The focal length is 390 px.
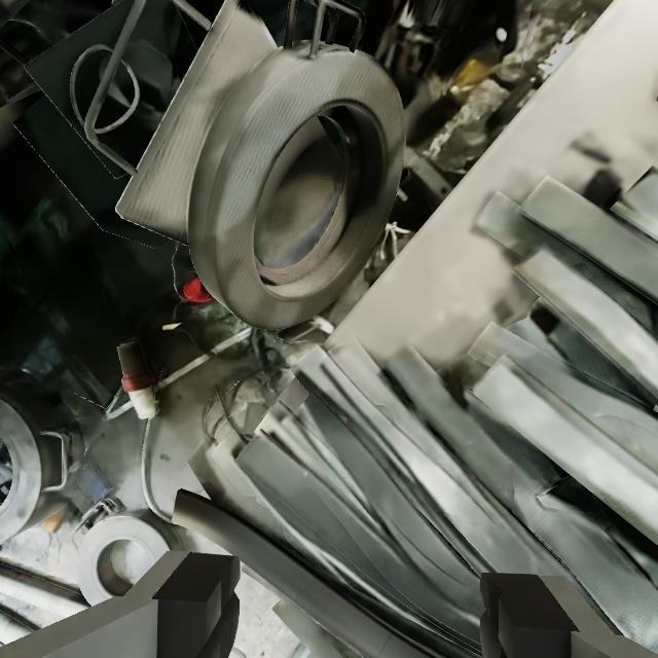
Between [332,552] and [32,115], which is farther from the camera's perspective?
[32,115]

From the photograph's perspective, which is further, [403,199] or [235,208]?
[403,199]

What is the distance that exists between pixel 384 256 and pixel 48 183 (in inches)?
37.68

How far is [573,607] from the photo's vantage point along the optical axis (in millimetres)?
64

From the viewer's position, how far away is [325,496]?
0.267 meters

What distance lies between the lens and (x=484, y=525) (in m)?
0.234

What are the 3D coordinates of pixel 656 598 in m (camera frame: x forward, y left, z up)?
(0.225, -0.189, -0.156)

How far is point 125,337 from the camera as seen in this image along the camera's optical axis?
1.075 metres

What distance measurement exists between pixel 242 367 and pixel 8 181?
860 millimetres

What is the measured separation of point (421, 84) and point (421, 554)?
3.379ft

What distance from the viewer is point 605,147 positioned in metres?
0.280

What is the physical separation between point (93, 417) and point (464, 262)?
3.755 ft

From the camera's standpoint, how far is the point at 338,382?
29.0cm

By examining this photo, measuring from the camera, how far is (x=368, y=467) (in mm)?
259

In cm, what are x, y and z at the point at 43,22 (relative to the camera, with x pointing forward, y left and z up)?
(72.4, 52.9, 56.9)

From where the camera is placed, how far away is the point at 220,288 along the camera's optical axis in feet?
2.045
